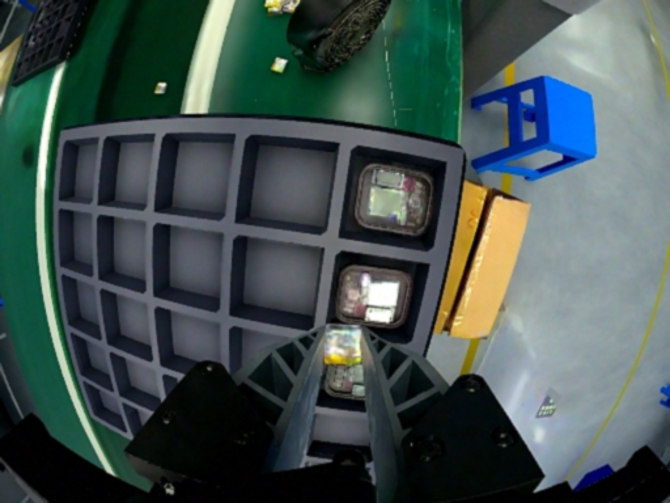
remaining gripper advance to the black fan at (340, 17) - 14.8cm
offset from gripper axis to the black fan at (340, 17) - left: 0.4cm, then up: 24.9cm
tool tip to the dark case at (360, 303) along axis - 4.4cm
